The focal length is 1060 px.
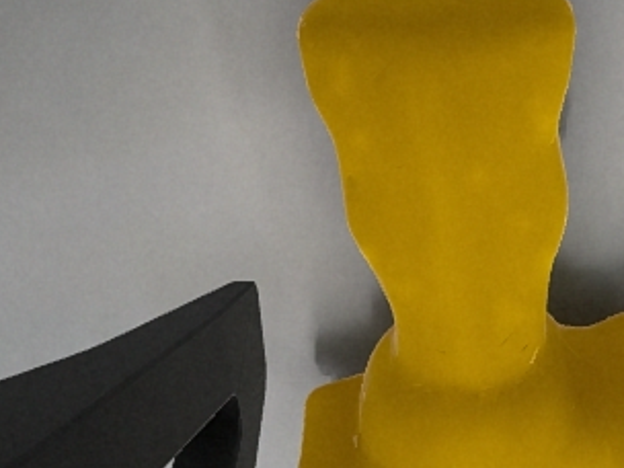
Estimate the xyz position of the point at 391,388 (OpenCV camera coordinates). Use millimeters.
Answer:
(15, 28, 194)

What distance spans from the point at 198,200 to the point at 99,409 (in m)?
0.125

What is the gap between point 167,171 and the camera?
0.196m

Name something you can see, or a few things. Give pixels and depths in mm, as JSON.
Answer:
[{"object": "yellow toy hammer", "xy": [454, 202], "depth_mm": 159}]

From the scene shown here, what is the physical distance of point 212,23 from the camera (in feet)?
0.573

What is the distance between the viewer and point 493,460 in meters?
0.189

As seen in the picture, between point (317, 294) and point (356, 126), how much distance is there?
65 mm

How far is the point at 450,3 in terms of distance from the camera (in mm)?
149

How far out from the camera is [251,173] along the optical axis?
0.195m

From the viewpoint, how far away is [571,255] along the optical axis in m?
0.205

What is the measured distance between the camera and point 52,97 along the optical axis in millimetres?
186

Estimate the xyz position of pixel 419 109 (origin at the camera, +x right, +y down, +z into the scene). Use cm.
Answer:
(1.5, -1.8, 15.0)

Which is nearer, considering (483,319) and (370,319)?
(483,319)

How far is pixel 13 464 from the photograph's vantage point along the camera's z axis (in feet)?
0.210

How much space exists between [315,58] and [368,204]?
0.025 m

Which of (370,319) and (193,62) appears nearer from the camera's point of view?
(193,62)

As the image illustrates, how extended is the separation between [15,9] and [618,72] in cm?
9.9
